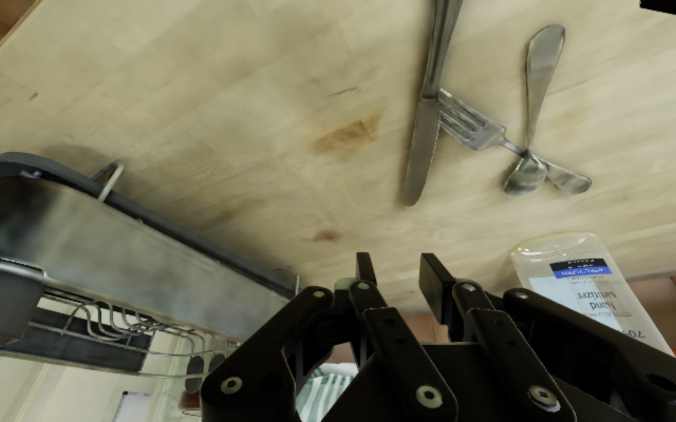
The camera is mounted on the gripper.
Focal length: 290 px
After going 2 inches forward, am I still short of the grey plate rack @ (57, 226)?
no
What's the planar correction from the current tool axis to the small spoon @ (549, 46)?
right 4.1 inches and up 5.1 inches
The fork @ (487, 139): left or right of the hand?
right
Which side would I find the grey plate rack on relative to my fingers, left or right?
left
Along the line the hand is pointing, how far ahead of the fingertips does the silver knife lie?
1.3 inches
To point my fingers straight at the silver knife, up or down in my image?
up
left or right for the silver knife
right
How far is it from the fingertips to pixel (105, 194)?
8.9 inches
